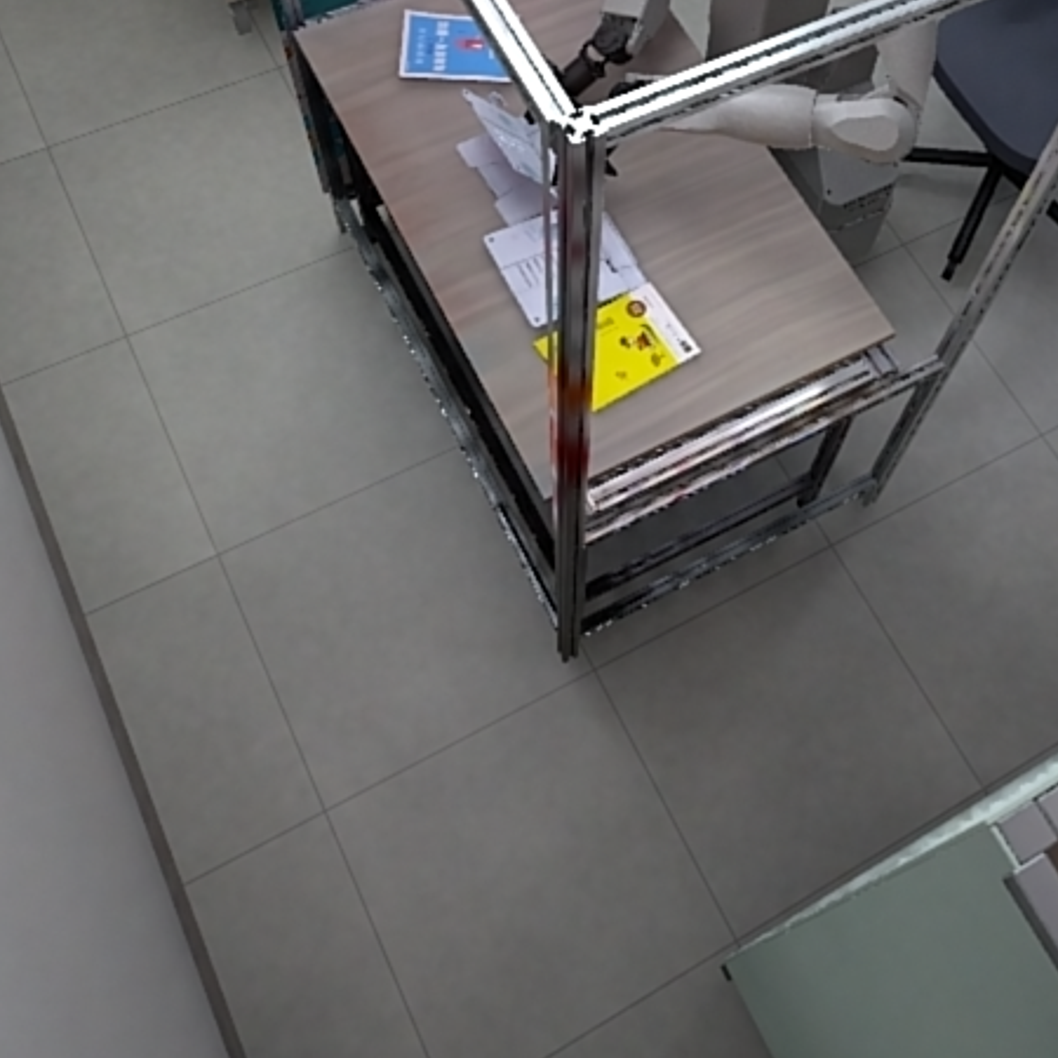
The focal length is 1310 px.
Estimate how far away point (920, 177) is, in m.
3.44
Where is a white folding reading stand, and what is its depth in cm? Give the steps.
Pixel: (518, 142)
Opposite edges: (499, 94), (499, 211)
Apparent size = 211 − 94 = 117 px
True size ≈ 22.3 cm
Depth = focal length × true size ÷ apparent size = 1310 × 22.3 ÷ 117 = 249.7 cm
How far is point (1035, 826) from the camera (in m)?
0.93
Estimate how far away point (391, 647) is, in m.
2.75
